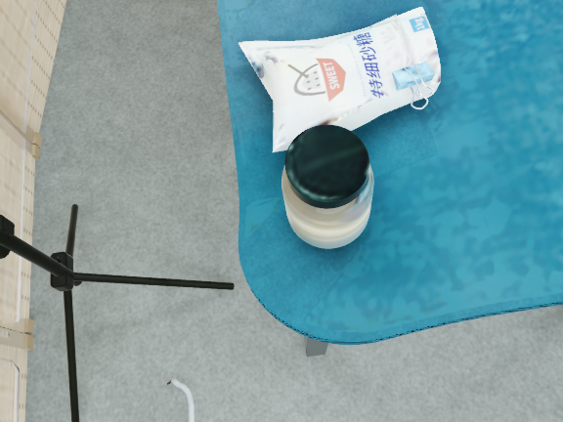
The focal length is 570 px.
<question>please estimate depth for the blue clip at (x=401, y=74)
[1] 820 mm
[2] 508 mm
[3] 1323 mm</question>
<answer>2</answer>
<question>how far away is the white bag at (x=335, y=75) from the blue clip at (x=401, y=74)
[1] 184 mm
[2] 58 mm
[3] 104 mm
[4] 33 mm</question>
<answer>2</answer>
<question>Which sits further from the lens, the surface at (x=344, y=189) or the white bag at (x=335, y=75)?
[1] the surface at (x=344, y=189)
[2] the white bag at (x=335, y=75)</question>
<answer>2</answer>
